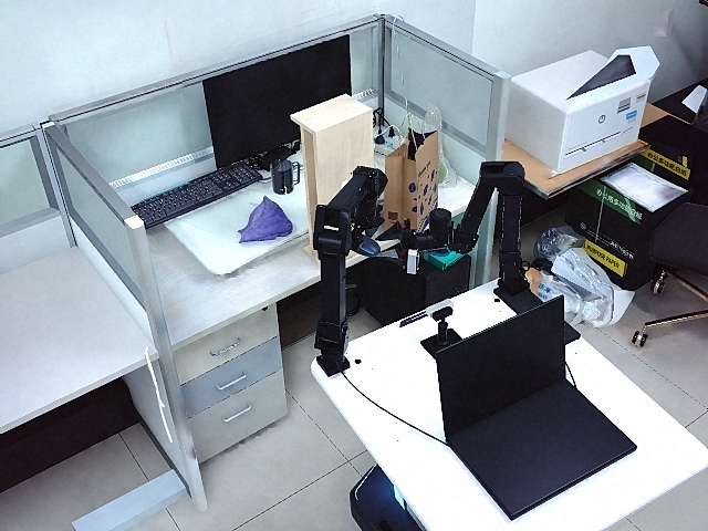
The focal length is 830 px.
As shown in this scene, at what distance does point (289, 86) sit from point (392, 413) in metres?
1.207

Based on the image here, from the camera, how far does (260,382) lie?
2.832m

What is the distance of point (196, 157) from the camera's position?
2.787m

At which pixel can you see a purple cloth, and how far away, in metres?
(261, 218), 2.614 metres

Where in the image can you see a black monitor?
(238, 128)

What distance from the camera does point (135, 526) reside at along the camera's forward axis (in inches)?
107.37

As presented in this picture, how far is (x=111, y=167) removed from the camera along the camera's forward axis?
103.43 inches

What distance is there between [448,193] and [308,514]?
1188 mm

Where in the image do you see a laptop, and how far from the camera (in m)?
(512, 395), 2.062 m

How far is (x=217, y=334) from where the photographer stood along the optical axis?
8.465 feet

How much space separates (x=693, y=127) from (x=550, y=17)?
2.513ft

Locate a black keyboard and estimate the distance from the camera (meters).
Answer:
(190, 193), 2.741 meters

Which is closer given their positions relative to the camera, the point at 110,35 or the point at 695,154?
the point at 110,35

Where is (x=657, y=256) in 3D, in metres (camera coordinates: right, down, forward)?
(1.171, -0.036, 3.188)

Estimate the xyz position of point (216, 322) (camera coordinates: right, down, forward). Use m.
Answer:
(-0.397, 0.164, 2.384)

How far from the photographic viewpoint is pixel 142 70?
2.542m

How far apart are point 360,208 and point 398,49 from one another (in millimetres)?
977

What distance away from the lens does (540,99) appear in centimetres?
312.1

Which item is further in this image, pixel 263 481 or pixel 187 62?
pixel 263 481

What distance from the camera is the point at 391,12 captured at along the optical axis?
3021 mm

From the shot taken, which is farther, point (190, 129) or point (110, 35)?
point (190, 129)
